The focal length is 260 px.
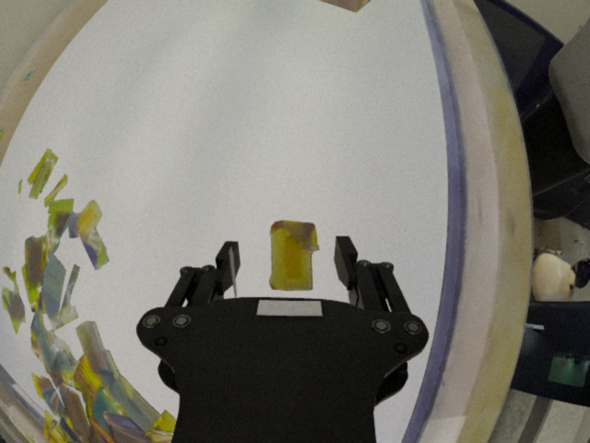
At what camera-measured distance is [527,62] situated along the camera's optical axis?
549 millimetres

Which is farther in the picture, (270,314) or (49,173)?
(49,173)

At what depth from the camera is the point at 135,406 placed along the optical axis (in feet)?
0.404

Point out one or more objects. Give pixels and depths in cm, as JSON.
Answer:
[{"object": "yellow rectangular slab", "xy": [293, 259], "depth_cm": 15.1}]

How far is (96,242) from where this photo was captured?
5.98 inches

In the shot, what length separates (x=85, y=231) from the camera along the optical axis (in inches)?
6.07

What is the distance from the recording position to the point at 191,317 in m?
0.071

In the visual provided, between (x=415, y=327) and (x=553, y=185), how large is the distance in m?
0.448

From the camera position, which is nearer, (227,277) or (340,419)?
(340,419)

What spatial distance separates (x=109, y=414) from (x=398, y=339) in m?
0.217

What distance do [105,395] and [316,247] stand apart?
198mm

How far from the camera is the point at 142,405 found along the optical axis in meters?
0.124

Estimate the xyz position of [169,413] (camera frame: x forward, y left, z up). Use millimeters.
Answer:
(127, 87, -133)

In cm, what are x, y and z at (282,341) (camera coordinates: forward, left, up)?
(6.4, 0.3, -3.3)

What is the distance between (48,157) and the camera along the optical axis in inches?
6.87

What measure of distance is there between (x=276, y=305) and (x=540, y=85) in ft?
4.414

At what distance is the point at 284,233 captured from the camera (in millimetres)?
154

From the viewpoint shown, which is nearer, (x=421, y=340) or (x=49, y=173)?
(x=421, y=340)
